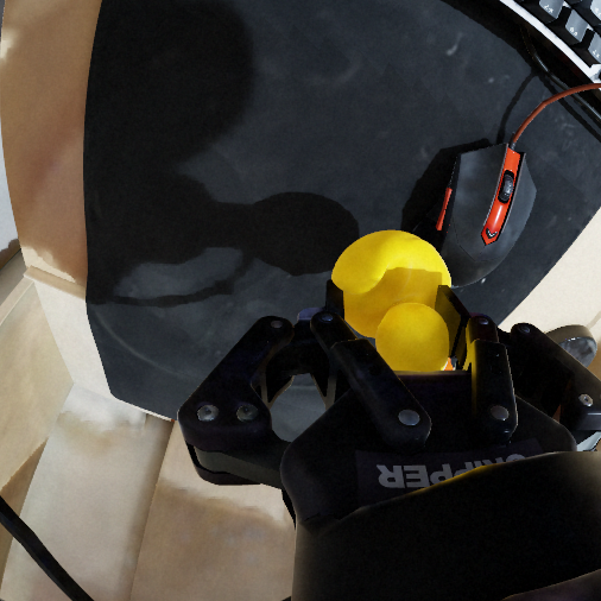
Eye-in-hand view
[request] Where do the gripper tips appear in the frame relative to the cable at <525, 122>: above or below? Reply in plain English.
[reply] The gripper tips appear below the cable at <525, 122> in the frame.
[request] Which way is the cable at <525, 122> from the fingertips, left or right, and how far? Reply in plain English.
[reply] Should be 3.5 inches right.
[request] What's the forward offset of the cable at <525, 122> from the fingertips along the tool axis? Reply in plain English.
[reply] Roughly 1.3 inches ahead of the tips.
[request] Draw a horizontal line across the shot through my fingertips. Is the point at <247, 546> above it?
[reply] No.
